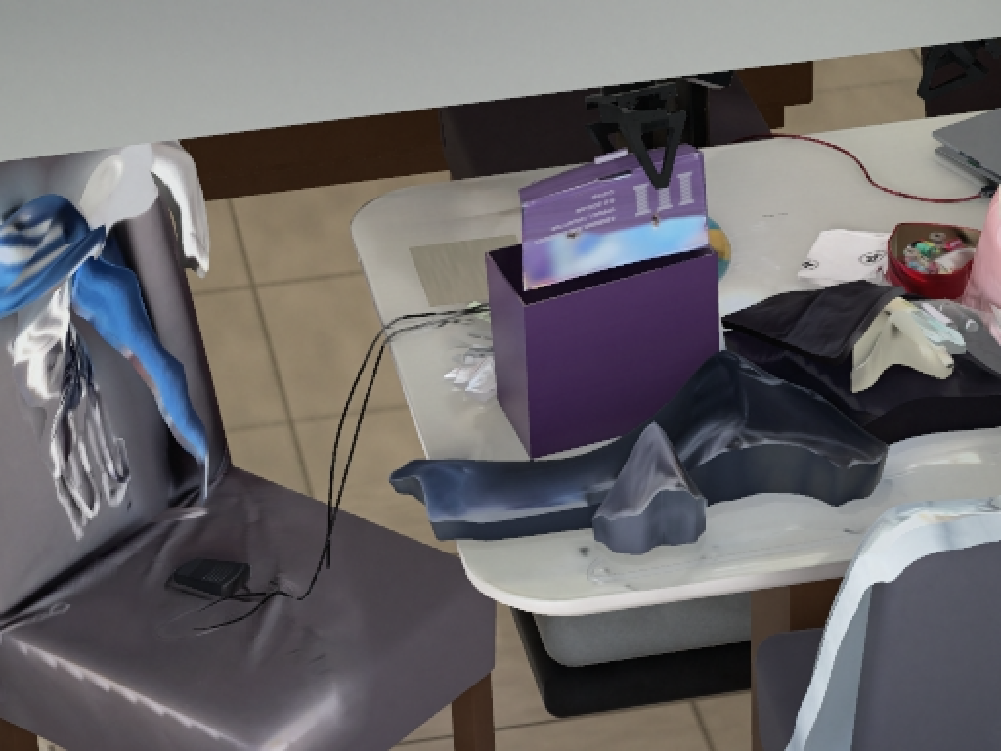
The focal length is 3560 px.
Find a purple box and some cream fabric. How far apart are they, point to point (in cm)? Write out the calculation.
Purple box: at (573, 376), depth ≈ 366.9 cm
Cream fabric: at (886, 331), depth ≈ 369.2 cm
Gap across the image ≈ 32.8 cm
Depth gap = 369.2 - 366.9 = 2.3 cm
Straight-line distance = √(gap across the image² + depth gap²) = √(32.8² + 2.3²) = 32.9 cm
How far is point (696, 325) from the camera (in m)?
3.699
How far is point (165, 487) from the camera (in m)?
4.231
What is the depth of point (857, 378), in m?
3.682
